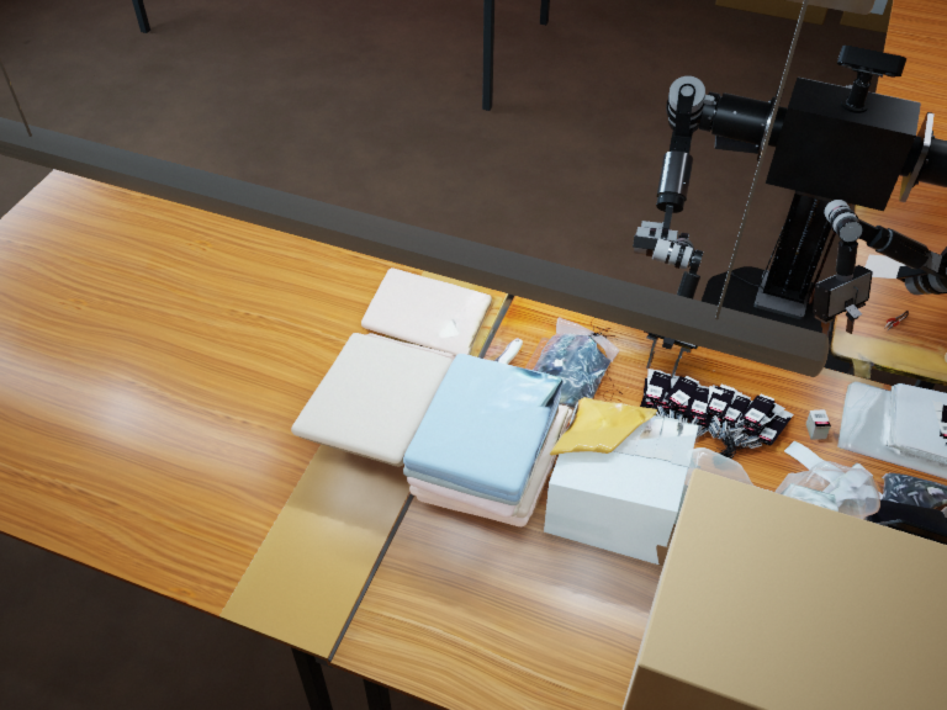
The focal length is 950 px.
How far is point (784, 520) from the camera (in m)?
1.726
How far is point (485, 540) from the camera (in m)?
2.175
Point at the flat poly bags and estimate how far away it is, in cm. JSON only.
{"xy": [866, 420], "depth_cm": 238.9}
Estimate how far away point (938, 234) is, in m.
2.893
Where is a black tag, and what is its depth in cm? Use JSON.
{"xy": [655, 379], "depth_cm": 246.5}
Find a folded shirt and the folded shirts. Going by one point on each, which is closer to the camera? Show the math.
Folded shirt: at (418, 313), depth ≈ 259.8 cm
Folded shirts: at (458, 452), depth ≈ 203.5 cm
Depths: 203.5 < 259.8
Answer: folded shirts
